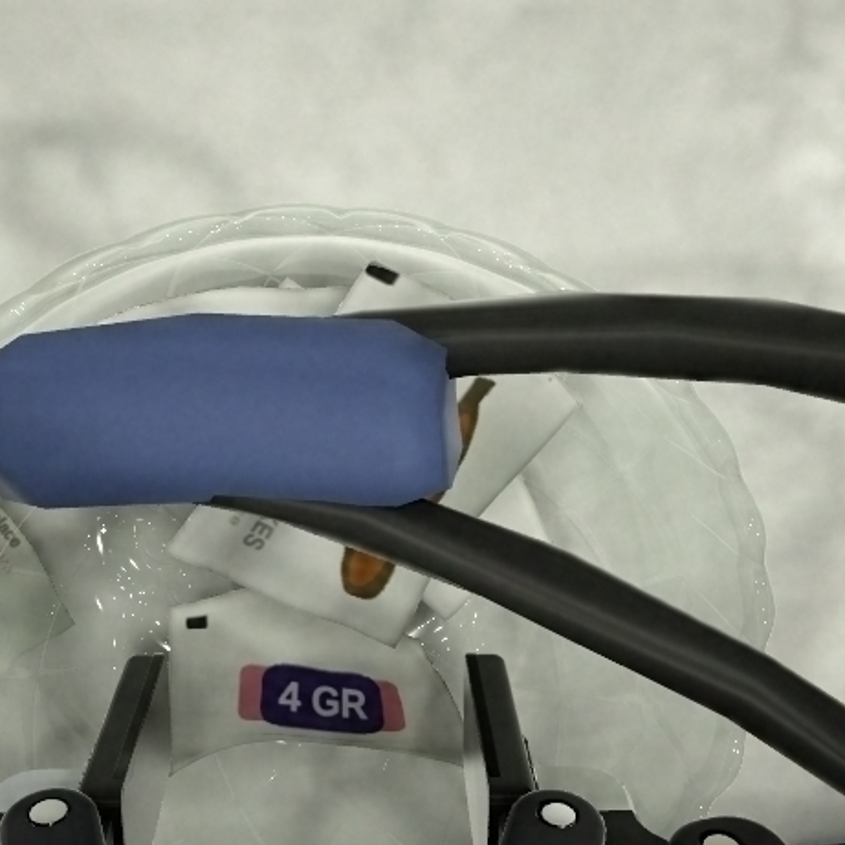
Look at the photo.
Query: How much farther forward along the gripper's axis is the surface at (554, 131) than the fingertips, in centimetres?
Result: Approximately 2.4 cm
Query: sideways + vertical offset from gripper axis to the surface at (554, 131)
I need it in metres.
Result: 0.038 m right, 0.090 m up
